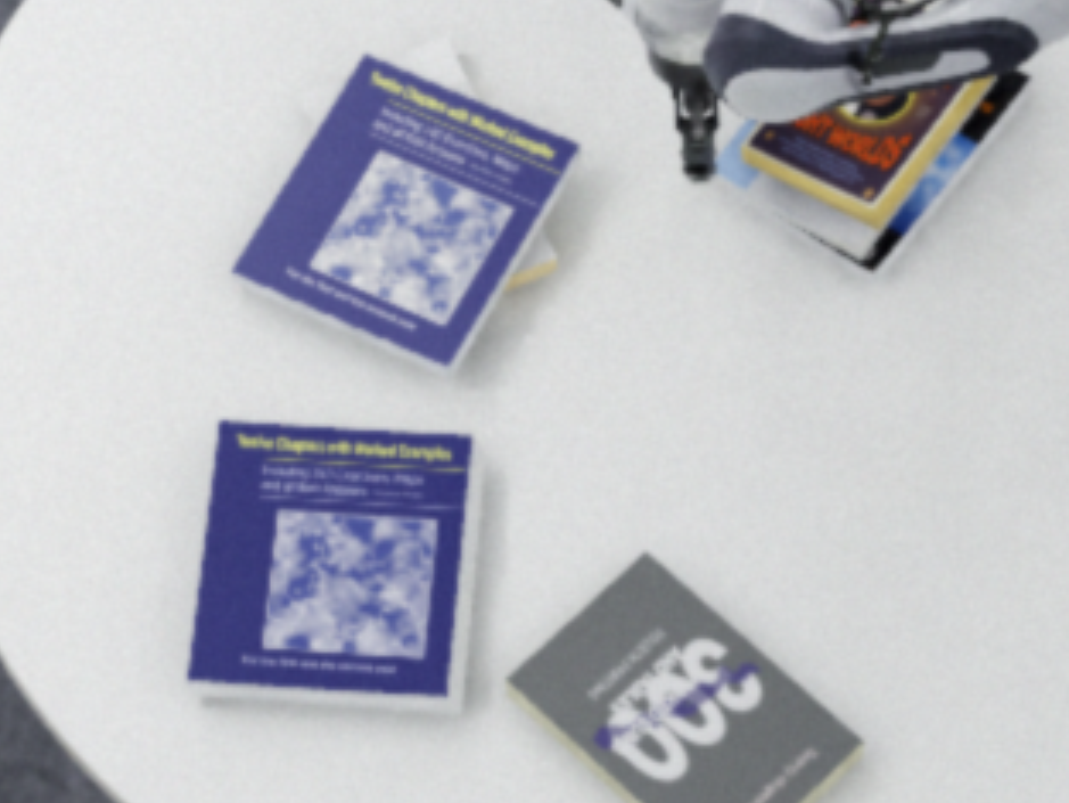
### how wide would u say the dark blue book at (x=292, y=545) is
I'd put it at 0.21m.

